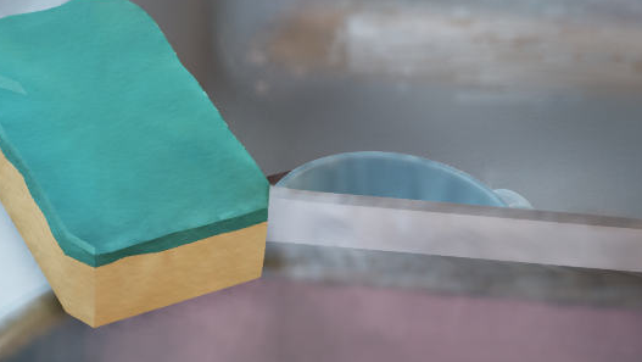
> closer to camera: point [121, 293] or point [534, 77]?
Point [121, 293].
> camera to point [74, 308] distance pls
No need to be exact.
~17 inches.
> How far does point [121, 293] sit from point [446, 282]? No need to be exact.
~3 inches.
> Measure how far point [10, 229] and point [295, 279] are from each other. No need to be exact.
~3 inches.
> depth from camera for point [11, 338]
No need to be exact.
~17 inches.
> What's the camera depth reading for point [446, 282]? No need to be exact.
~18 inches.
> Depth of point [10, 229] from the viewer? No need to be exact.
~18 inches.
